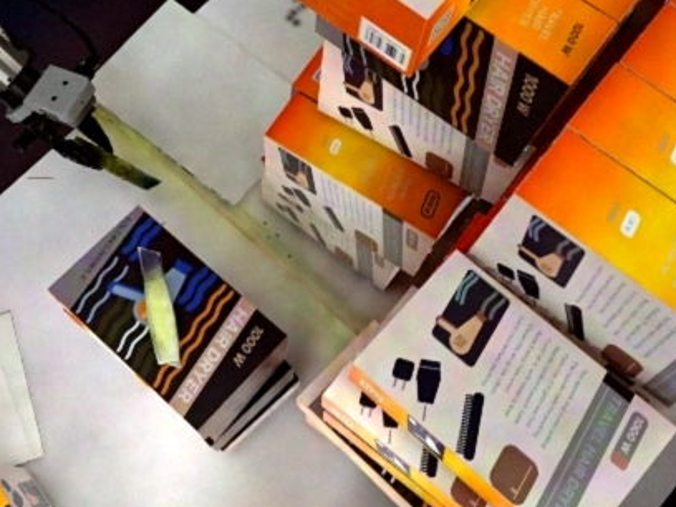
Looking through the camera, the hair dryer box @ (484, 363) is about 48.6 cm away.
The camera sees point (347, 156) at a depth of 66.9 cm.
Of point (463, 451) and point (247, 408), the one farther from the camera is point (247, 408).
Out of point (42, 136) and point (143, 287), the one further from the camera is point (42, 136).
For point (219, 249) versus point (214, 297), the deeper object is point (219, 249).
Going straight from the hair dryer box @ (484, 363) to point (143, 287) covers 30.4 cm.
